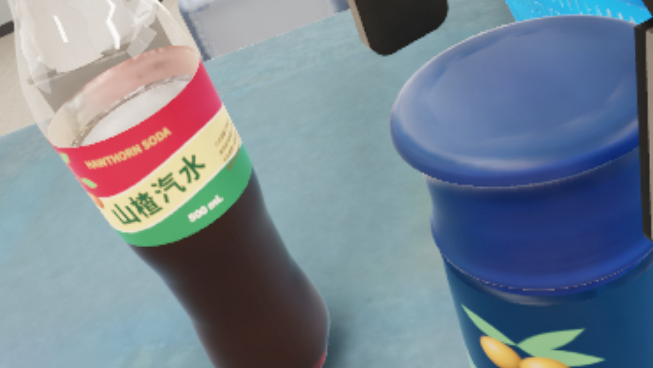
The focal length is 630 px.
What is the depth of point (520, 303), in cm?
12.5
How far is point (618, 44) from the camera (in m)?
0.11
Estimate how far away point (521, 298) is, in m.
0.12
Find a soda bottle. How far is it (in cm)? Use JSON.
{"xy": [264, 333], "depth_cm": 27.2}
